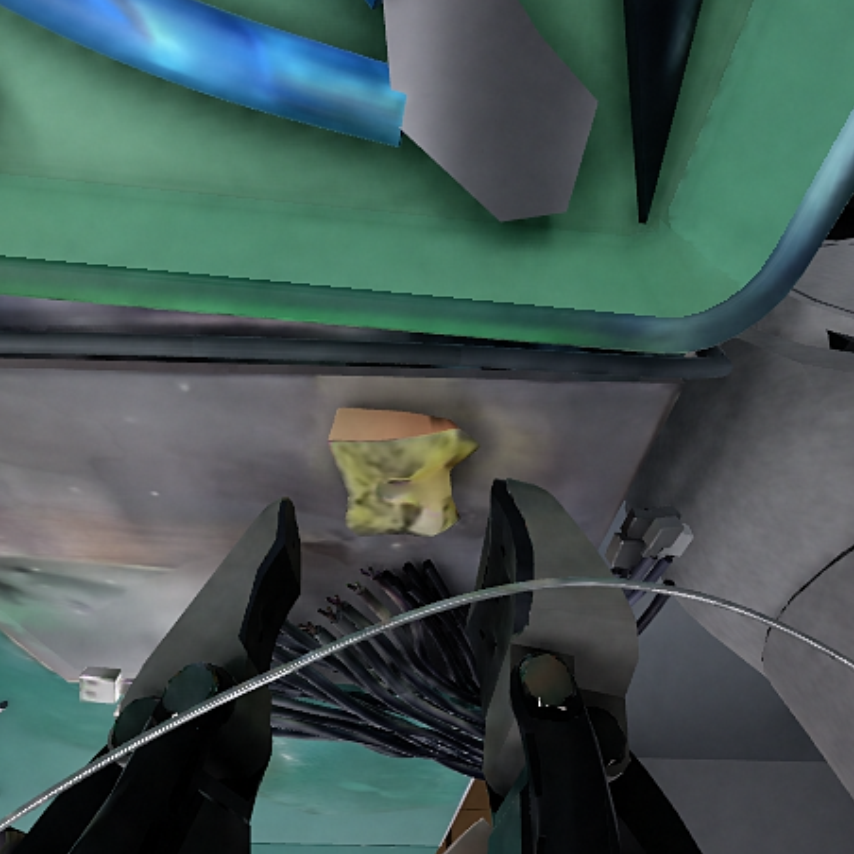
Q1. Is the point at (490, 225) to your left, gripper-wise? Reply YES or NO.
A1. NO

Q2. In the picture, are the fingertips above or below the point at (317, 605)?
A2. In the picture, the fingertips are above the point at (317, 605).

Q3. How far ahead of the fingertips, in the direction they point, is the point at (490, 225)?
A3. Projected onto the approach axis, the distance from the fingertips to the point at (490, 225) comes to 0.6 inches.

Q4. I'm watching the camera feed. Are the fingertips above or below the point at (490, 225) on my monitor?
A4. The fingertips appear below the point at (490, 225) in the image.

